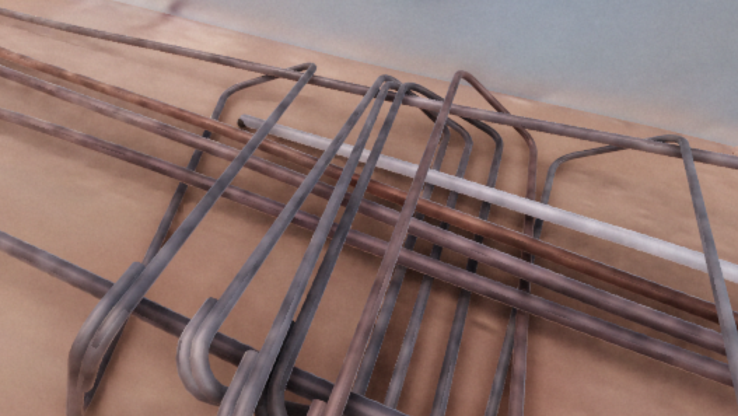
Q: Depth estimate for the surface at (175, 334), please. A rough figure will do. Tell me briefly.
A: Looks like 0.16 metres.
Q: What's the camera depth reading for the single long rebar at (510, 199)? A rough figure will do. Tell me briefly.
A: It's about 0.24 metres away.
Q: Is the surface at (135, 160) at a shallower depth than the loose stirrup at (723, 306)? (yes/no)
A: no
Q: If I drew a straight line from the stacked stirrup at (275, 411) to the surface at (135, 160), how long would it be? A rough figure will do. Tell me briefly.
A: approx 0.19 metres
